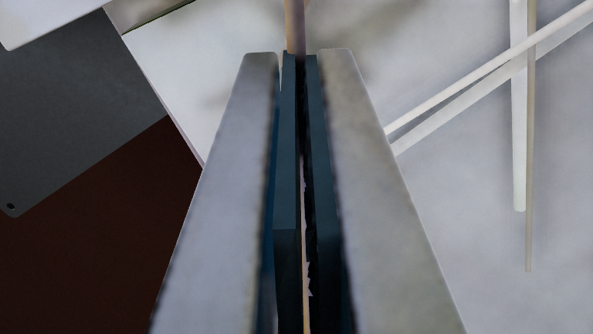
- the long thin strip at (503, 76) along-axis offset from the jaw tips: 2cm
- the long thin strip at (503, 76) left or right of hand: Right
